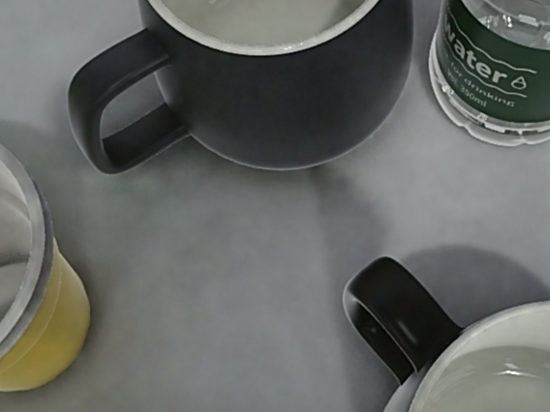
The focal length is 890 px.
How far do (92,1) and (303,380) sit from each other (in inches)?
6.83

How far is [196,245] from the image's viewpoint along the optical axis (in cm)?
32.4

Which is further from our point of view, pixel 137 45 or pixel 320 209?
pixel 320 209

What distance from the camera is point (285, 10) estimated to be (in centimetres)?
34.7

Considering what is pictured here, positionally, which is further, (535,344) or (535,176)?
(535,176)

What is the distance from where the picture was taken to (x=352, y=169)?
329 mm

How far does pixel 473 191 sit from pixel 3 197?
16.2 centimetres

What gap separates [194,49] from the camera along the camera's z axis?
10.03 inches

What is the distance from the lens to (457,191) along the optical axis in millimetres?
323

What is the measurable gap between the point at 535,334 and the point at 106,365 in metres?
0.145

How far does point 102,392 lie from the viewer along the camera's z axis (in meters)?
0.310

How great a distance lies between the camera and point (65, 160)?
33.9cm

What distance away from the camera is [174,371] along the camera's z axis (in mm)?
310

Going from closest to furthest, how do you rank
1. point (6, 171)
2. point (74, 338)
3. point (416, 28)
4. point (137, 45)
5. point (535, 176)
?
1. point (6, 171)
2. point (137, 45)
3. point (74, 338)
4. point (535, 176)
5. point (416, 28)

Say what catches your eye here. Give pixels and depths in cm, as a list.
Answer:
- dark grey mug (273, 29): 34.4 cm

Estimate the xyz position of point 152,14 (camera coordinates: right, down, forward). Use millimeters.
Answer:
(-35, -55, 259)

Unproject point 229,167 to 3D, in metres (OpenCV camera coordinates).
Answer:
(-0.017, -0.014, 0.333)

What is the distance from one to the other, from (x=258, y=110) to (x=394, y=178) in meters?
0.075
